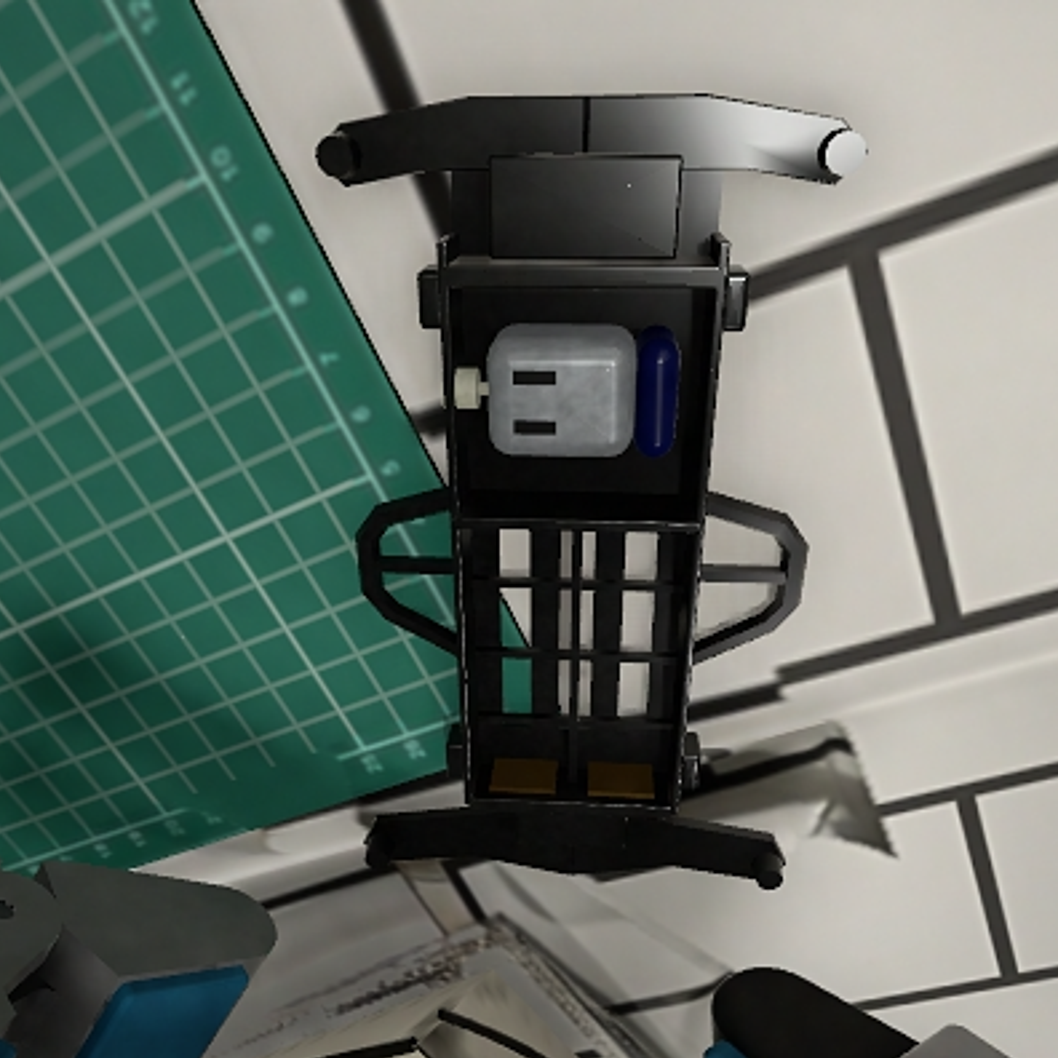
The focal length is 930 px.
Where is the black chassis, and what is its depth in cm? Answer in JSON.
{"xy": [586, 292], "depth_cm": 13.8}
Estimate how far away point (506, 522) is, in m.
0.143
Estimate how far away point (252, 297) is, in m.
0.144
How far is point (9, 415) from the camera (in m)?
0.158
